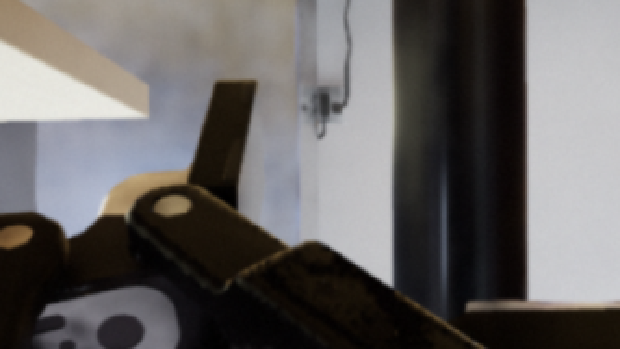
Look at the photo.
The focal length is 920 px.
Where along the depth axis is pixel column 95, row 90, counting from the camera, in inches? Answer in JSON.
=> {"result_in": 25.0}
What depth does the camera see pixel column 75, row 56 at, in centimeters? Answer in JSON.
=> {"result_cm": 59.0}
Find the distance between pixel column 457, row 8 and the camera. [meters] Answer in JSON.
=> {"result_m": 0.240}
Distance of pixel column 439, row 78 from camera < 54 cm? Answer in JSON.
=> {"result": true}
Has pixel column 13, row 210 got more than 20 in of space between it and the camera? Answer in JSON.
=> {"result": true}
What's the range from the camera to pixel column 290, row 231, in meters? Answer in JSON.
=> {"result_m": 1.783}
